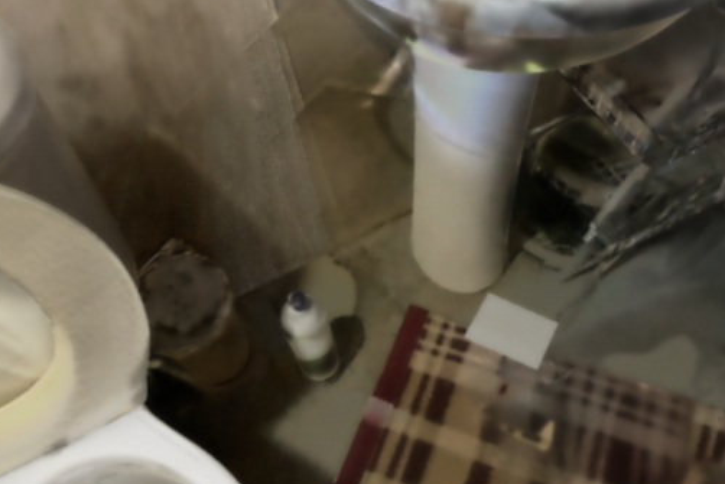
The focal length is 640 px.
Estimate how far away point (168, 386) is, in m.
1.226
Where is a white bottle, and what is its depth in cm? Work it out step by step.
Pixel: (308, 353)
Endpoints: (290, 346), (331, 330)
Apparent size = √((331 - 290)² + (346 - 330)²) = 44 px
Real size ≈ 7.4 cm
Distance from the camera = focal length · real size / apparent size = 640 · 7.4 / 44 = 107.6 cm
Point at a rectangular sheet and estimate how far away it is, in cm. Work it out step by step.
Pixel: (533, 338)
Endpoints: (476, 315), (547, 346)
Apparent size = √((547 - 476)² + (346 - 315)²) = 77 px
Real size ≈ 14.8 cm
Distance from the camera = focal length · real size / apparent size = 640 · 14.8 / 77 = 123.0 cm
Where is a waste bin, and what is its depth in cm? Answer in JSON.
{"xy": [211, 343], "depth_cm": 103.3}
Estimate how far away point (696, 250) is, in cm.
131.4
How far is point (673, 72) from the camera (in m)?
0.993
